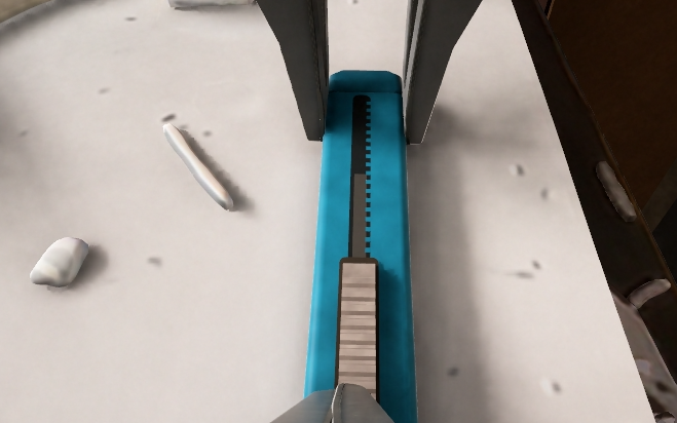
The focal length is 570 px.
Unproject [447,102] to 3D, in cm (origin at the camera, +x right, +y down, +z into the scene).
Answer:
(3.5, -3.5, 18.0)

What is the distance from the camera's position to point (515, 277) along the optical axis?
141mm

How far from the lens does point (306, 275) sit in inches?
5.60

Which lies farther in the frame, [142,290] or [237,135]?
[237,135]

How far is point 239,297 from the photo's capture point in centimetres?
13.9

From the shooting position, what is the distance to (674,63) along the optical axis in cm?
55.6

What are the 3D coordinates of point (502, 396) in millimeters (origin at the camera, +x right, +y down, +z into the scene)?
(35, 40, 123)

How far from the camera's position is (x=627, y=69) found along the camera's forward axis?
555 millimetres

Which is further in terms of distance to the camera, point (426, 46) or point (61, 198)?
point (61, 198)

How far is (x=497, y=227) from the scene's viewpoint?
15.0 centimetres

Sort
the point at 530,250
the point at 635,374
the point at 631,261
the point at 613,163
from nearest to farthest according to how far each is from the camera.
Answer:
the point at 635,374, the point at 530,250, the point at 631,261, the point at 613,163

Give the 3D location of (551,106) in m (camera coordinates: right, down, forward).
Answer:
(0.078, -0.039, 0.208)

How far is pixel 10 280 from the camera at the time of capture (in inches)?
5.62

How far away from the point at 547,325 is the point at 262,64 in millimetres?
122

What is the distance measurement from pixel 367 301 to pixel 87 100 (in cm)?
11.8

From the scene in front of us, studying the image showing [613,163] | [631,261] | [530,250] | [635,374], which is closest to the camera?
[635,374]

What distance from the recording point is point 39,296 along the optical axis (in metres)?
0.140

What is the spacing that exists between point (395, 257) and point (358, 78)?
0.212 feet

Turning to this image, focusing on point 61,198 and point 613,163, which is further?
point 613,163

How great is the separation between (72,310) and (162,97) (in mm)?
76

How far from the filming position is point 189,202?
0.157 m

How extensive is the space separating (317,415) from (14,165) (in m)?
0.130
